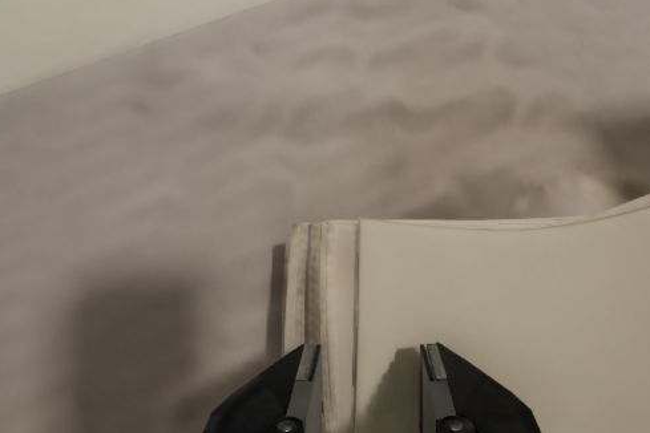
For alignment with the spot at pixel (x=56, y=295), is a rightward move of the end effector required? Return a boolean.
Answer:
False
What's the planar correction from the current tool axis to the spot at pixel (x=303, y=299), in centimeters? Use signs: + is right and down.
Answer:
(-2.5, -1.5)
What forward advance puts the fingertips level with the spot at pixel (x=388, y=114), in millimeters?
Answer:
112
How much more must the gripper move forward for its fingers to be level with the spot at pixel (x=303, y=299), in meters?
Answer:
0.037
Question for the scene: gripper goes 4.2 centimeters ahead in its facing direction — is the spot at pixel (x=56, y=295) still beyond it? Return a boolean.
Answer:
True
